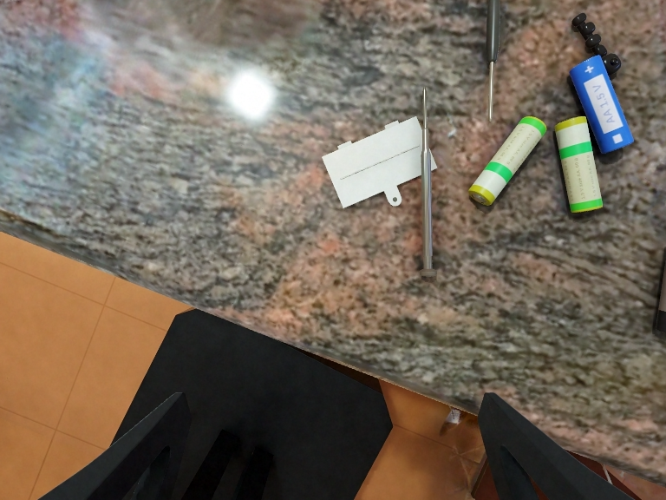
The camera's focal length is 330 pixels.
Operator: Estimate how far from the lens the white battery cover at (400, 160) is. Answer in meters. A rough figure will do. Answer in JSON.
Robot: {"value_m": 0.19}
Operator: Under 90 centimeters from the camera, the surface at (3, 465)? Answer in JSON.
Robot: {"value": false}
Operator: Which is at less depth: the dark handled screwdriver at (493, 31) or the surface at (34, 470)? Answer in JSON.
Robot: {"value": "dark handled screwdriver at (493, 31)"}
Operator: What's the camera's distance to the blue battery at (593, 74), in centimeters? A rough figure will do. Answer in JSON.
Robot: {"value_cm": 17}
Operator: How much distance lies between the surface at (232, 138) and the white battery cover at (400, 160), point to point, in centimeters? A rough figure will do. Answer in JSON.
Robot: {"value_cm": 10}
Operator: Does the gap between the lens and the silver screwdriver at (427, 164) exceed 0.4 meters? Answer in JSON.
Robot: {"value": false}
